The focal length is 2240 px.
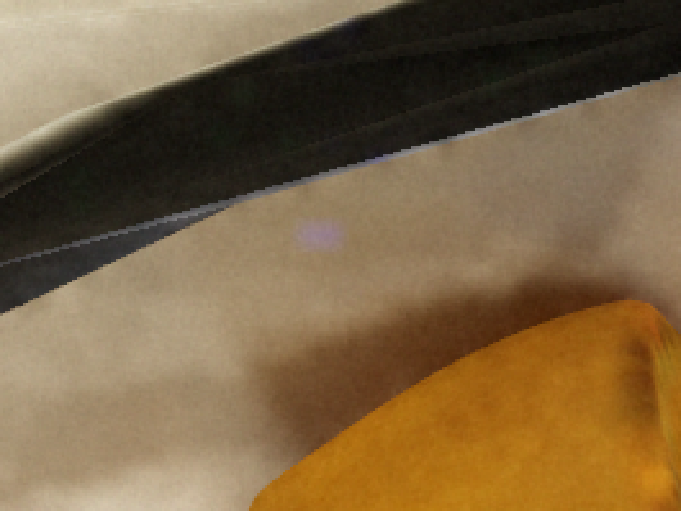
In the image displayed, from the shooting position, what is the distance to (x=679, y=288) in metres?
0.196

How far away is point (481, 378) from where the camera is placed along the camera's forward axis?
18.1 centimetres

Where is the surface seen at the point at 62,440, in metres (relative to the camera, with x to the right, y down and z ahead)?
(-0.025, 0.016, 0.198)

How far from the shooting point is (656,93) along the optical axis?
17.0cm

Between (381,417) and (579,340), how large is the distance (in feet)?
0.059

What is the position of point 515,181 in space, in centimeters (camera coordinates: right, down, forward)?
(1.4, -0.6, 17.7)

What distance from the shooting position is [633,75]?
0.070 m

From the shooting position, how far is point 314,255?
7.09 inches

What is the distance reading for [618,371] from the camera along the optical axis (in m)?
0.173

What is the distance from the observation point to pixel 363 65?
0.229 ft

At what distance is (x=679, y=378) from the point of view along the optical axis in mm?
190

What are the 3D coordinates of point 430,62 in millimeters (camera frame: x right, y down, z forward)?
(3, -6, 70)

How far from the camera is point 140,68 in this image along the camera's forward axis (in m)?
0.156
